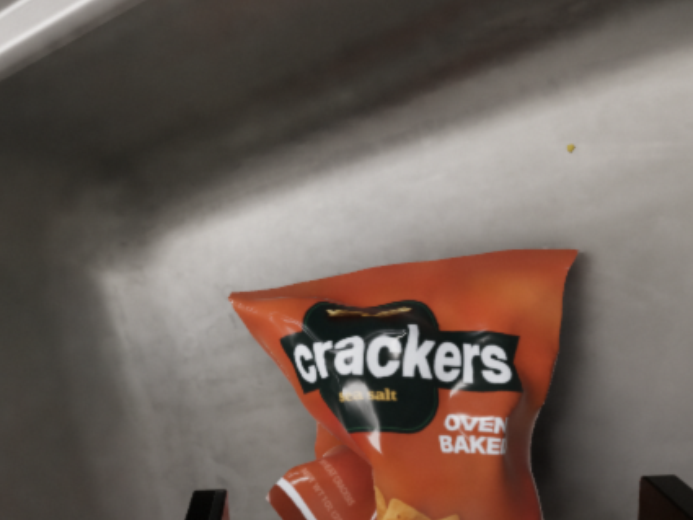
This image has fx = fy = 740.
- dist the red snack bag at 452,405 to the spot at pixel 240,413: 12.6 cm
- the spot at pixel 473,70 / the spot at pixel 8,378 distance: 23.2 cm
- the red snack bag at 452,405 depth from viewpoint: 25.6 cm
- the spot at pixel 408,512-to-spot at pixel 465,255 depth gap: 5.5 cm
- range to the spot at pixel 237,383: 34.5 cm
